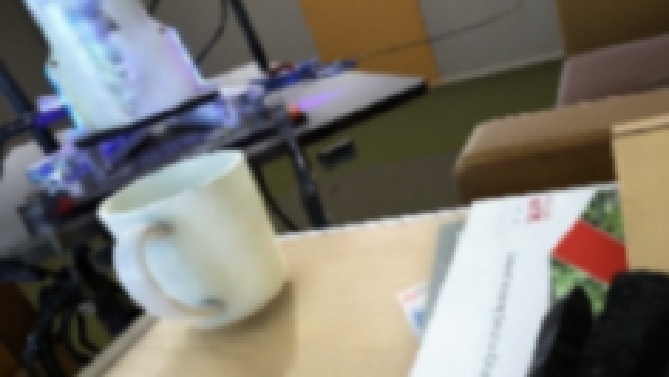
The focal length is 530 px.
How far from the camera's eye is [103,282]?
24.44 inches

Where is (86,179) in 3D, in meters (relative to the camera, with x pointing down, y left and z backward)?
(-0.005, 0.257, -0.673)

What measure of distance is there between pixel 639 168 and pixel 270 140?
1.477 feet

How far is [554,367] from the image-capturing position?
0.516 ft

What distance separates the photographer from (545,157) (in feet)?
1.52

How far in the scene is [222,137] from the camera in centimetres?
69.6

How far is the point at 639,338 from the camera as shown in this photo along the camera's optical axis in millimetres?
138

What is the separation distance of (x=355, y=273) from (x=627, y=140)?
0.695 feet

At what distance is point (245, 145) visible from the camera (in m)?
0.66

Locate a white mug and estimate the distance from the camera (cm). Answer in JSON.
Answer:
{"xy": [222, 256], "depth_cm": 35.4}

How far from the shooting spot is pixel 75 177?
0.68 metres

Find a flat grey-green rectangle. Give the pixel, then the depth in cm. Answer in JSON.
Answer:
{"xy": [449, 231], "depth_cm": 37.2}

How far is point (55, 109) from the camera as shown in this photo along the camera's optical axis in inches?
29.88

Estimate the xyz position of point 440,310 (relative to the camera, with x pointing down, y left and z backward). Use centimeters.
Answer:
(6.9, -6.2, -28.7)
